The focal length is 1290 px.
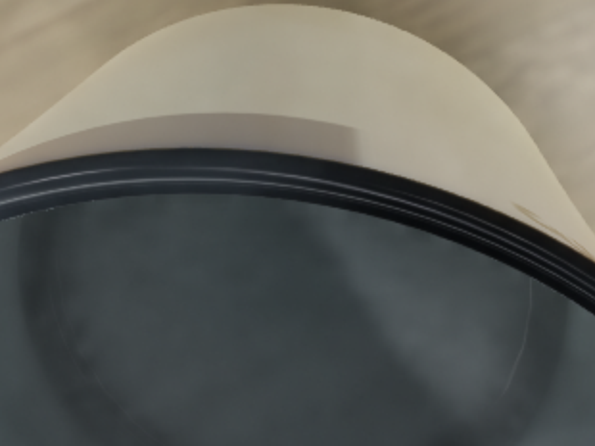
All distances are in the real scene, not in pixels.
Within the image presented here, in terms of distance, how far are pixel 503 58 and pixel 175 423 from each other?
76 mm

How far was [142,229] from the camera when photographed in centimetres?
15.9

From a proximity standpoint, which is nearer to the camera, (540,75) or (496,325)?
(496,325)

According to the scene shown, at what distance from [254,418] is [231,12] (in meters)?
0.052

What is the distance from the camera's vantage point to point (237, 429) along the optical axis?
165mm

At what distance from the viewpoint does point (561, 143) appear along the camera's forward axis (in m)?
0.200

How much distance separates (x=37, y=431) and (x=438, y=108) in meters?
0.068

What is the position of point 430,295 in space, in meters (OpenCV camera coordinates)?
(0.017, 0.009, 0.160)

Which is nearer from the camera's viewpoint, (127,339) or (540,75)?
(127,339)

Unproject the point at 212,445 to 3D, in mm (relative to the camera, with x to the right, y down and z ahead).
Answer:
(-11, 28, 166)

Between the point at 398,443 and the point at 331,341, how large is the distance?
0.052ft

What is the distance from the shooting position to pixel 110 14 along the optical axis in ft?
0.645

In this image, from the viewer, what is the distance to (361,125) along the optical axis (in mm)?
84

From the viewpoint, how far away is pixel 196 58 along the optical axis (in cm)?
11.3

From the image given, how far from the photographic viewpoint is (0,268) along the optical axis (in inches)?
5.84

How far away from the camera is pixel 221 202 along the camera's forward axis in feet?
0.520

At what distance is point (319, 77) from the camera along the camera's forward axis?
0.339 ft

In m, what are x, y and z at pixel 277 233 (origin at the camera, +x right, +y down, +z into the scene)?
(-0.002, 0.001, 0.159)

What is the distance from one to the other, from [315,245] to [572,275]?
0.316 ft
